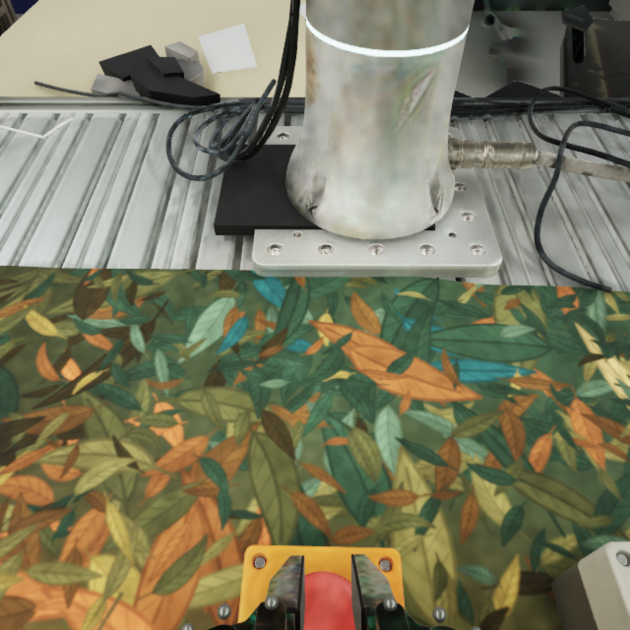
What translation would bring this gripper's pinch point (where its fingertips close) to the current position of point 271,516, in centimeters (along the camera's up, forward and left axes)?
(-2.9, 13.6, 3.2)

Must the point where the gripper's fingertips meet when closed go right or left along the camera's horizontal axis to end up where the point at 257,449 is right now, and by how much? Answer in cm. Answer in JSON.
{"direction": "left", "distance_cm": 4.4}

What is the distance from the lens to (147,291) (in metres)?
0.441

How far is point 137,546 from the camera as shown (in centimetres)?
31.1

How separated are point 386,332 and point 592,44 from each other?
58.24 inches

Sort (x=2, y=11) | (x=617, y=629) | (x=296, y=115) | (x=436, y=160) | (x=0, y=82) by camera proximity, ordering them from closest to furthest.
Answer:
1. (x=617, y=629)
2. (x=436, y=160)
3. (x=296, y=115)
4. (x=0, y=82)
5. (x=2, y=11)

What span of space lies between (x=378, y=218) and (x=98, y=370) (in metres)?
0.258

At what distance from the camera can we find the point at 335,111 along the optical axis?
0.399 meters

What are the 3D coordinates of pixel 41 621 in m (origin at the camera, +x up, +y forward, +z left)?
(-0.171, 0.287, 0.153)

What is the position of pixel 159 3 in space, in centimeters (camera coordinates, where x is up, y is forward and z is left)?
(55.3, 91.2, 27.5)

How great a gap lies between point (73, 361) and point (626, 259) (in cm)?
49.8

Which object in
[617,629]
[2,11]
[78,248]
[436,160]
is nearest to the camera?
[617,629]

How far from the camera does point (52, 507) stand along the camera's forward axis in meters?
0.326

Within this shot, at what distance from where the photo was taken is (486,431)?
36.1 centimetres

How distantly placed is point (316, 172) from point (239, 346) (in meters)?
0.166

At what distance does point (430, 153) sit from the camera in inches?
16.83

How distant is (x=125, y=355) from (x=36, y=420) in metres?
0.075

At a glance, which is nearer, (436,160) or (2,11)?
(436,160)

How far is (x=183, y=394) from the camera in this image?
14.88 inches

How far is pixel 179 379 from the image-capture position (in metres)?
0.387

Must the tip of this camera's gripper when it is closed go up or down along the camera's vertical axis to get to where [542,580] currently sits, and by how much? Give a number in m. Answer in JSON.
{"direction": "down", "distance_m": 0.058}

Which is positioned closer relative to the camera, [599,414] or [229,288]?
[599,414]

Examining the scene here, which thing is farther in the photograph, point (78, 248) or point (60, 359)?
point (78, 248)

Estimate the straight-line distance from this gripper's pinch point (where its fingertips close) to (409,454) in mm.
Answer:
172

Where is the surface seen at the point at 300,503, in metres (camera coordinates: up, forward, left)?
(-0.121, 0.329, 0.009)

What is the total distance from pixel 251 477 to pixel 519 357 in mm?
223

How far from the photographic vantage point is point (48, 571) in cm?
30.3
